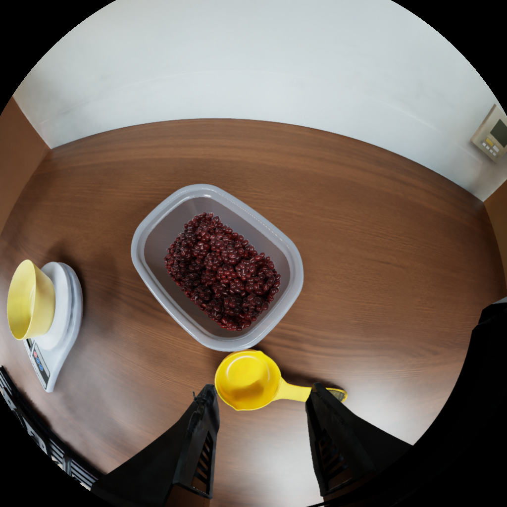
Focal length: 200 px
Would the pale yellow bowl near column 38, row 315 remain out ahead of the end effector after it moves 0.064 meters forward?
No

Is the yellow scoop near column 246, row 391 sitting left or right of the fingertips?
Left

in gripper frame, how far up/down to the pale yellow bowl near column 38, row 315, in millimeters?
Down 19 millimeters

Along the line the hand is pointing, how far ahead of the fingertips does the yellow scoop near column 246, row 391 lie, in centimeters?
7.1 centimeters

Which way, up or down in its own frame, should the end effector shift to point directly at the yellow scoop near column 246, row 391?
Down

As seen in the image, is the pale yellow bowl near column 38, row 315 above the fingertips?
Yes

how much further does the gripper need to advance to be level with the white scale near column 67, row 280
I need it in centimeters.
11.3 centimeters

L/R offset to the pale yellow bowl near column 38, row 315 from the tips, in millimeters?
Left 281 millimeters

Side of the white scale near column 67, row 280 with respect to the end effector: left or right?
Left

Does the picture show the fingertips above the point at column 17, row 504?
Yes

